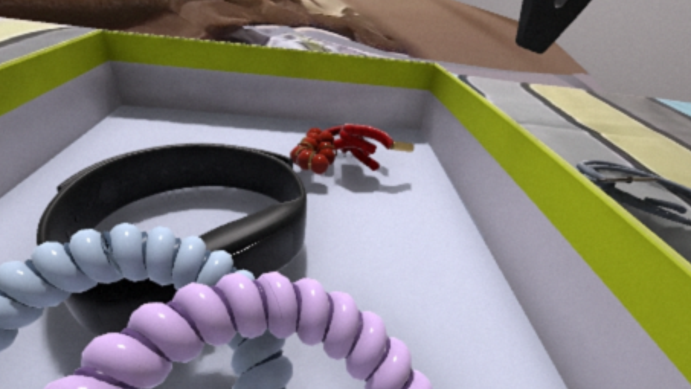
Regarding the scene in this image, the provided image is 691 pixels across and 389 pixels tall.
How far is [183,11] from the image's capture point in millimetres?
506

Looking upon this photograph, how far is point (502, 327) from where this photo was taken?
81 millimetres

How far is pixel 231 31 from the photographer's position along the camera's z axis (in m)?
0.472

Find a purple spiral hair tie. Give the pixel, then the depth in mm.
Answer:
(113, 366), 36 mm

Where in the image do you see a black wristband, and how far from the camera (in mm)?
[66,211], 76 mm

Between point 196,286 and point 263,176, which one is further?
point 263,176

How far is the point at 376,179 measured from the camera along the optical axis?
5.16 inches

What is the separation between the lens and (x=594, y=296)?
7.0 cm

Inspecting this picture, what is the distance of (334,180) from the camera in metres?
0.127

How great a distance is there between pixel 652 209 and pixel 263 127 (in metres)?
0.159

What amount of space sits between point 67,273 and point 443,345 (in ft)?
0.238

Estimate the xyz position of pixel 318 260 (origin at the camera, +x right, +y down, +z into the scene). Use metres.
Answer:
(-0.008, 0.018, 0.092)

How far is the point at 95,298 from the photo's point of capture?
0.183ft

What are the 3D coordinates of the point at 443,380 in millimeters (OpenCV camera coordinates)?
(20, 39, 68)

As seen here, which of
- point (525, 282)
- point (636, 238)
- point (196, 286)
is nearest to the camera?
point (196, 286)

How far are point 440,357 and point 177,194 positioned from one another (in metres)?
0.091

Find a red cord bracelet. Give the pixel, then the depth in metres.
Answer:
(353,141), 0.121 metres

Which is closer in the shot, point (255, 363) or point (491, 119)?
point (255, 363)

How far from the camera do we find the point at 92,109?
0.137 meters

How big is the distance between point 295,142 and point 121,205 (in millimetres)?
73
